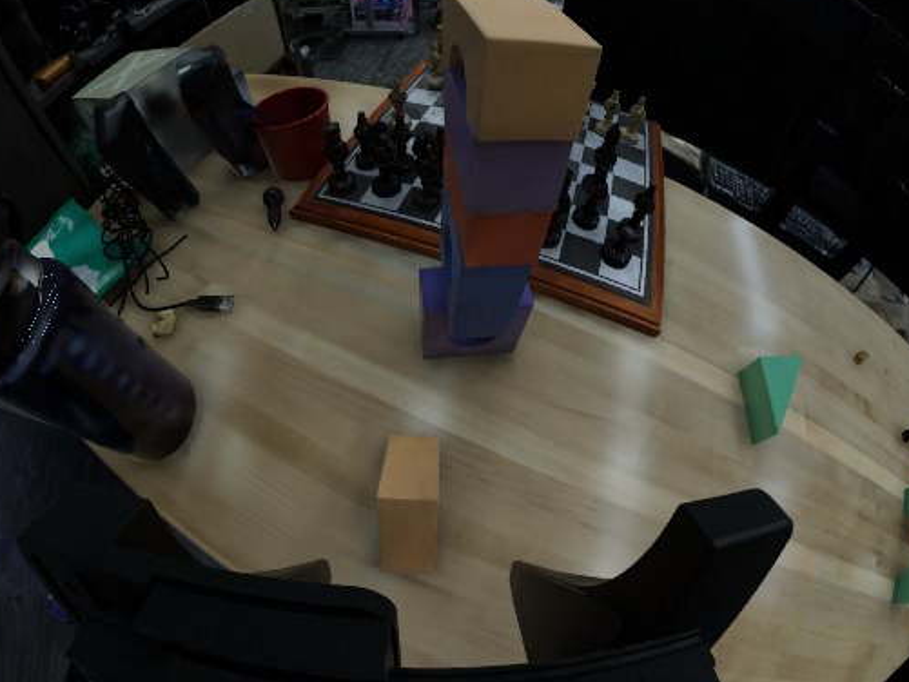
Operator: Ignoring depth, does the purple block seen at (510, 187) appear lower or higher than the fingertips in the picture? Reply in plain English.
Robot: The purple block seen at (510, 187) is higher in the picture.
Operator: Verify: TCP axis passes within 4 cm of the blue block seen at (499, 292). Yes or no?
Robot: no
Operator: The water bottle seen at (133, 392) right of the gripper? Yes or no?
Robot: no
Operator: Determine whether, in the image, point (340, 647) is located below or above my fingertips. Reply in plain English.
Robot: In the image, point (340, 647) is below the fingertips.
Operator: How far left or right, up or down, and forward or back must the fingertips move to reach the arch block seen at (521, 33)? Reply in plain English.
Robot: Estimate: 2.8 cm to the right, 18.7 cm up and 1.0 cm forward.
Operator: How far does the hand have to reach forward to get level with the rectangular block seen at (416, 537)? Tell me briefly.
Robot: Around 8.2 cm forward.
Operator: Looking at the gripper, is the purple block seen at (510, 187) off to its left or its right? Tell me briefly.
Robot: Right.
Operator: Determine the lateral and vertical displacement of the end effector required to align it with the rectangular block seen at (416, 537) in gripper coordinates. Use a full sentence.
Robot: It's 0.3 cm to the left and 6.5 cm down in the gripper's frame.
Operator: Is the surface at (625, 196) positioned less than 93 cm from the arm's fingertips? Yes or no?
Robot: yes
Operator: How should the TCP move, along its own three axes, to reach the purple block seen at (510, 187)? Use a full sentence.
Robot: Move the gripper 3.2 cm to the right, 14.0 cm up and 4.9 cm forward.
